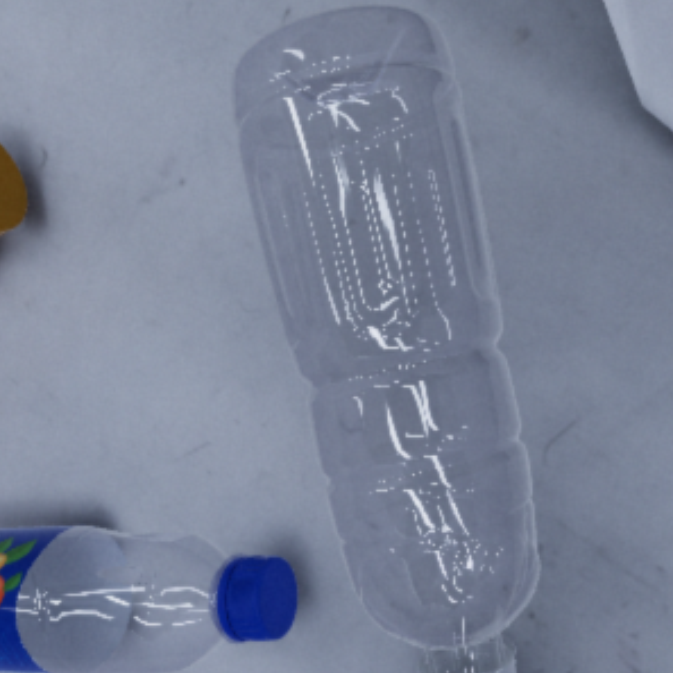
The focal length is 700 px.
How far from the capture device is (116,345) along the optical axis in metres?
0.30

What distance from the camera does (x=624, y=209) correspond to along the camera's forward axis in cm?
22.1

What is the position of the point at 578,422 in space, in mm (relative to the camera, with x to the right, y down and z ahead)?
(82, 30, 225)

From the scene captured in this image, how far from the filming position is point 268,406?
274 mm

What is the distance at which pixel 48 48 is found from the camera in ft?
1.02

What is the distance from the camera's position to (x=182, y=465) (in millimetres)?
291

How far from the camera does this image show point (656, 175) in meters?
0.22

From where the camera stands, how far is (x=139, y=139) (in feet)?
0.97

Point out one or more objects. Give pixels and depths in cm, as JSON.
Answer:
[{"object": "clear plastic bottle", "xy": [365, 227], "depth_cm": 18.7}]

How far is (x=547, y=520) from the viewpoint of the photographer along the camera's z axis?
0.23 meters

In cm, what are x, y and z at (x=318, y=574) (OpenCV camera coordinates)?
(-0.7, 9.6, 26.6)

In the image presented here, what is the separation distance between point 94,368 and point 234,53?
0.13 m
